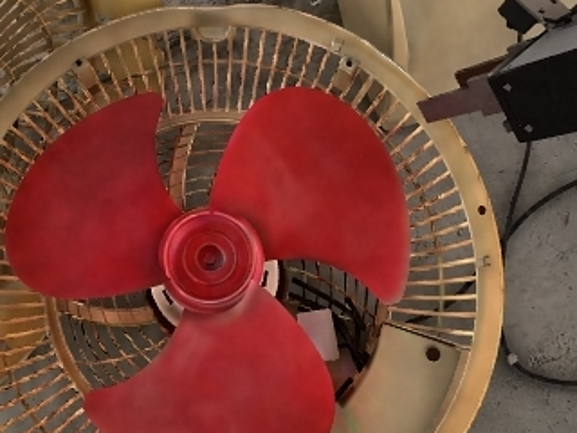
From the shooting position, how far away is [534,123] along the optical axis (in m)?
0.527

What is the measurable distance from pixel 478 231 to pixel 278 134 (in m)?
0.159

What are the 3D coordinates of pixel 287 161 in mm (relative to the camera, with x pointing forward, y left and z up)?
(636, 1, 39)

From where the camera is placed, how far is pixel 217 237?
62.2 centimetres

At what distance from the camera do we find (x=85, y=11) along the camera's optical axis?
69.6cm

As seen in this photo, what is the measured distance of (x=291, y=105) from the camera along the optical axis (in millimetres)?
639

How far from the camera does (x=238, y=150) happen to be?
622 mm

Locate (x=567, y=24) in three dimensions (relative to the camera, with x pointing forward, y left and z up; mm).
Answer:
(547, -163, 114)

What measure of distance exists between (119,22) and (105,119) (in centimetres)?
7.8

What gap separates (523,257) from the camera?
2.586 ft

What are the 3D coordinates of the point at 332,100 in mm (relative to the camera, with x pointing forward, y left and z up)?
(651, -31, 84)

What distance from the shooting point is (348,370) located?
720mm

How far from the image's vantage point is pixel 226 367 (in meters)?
0.617

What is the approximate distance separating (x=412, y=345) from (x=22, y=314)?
1.073 ft

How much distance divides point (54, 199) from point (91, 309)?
0.126 meters

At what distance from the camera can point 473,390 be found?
0.637 meters
